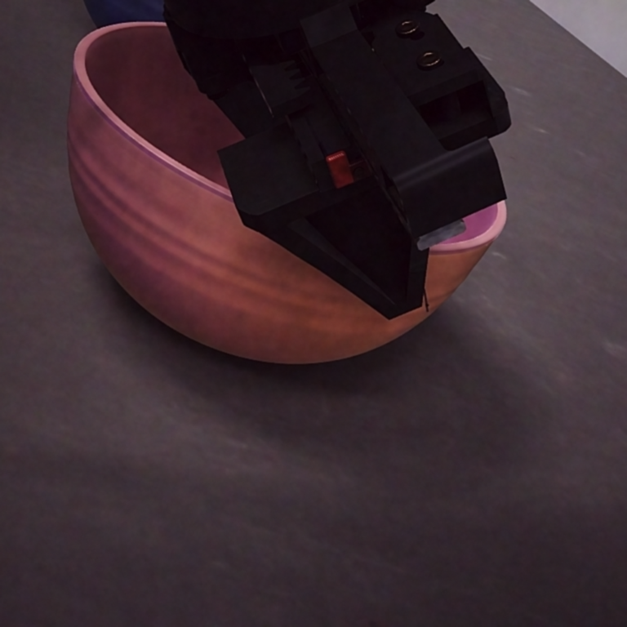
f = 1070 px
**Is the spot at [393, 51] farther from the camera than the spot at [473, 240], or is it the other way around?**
the spot at [473, 240]

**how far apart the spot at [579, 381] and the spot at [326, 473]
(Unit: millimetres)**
~154 mm

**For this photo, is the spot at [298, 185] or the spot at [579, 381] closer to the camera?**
the spot at [298, 185]

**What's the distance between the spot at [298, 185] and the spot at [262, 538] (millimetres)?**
~111 mm

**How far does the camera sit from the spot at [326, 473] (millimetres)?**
~321 mm

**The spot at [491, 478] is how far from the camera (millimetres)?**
~352 mm

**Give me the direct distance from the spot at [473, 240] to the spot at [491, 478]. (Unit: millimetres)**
~83 mm

